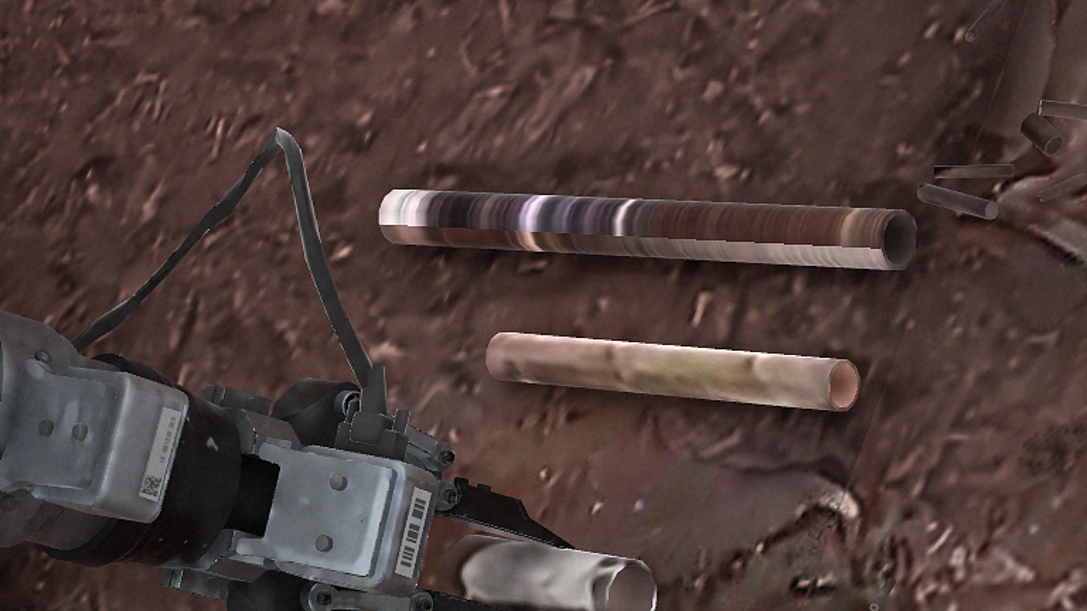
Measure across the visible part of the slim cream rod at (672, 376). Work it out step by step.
Real size ≈ 1.8 cm
Edges: (671, 395), (675, 346)
Apparent size = √((675 − 671)² + (395 − 346)²) = 49 px
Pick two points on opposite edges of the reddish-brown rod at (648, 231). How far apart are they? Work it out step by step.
Real size ≈ 2.2 cm
Edges: (647, 257), (650, 199)
Apparent size = √((650 − 647)² + (257 − 199)²) = 58 px
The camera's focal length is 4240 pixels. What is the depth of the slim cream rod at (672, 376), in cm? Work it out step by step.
Depth = focal length × real size ÷ apparent size = 4240 × 1.8 ÷ 49 = 155.8 cm
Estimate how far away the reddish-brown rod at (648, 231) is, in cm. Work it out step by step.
Depth = focal length × real size ÷ apparent size = 4240 × 2.2 ÷ 58 = 160.8 cm
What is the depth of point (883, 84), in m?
1.567
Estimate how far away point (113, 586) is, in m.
1.693
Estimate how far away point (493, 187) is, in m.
1.671
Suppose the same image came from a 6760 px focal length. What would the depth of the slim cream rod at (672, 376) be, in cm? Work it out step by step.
Depth = focal length × real size ÷ apparent size = 6760 × 1.8 ÷ 49 = 248.3 cm
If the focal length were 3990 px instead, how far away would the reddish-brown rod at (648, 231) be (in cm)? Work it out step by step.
Depth = focal length × real size ÷ apparent size = 3990 × 2.2 ÷ 58 = 151.3 cm
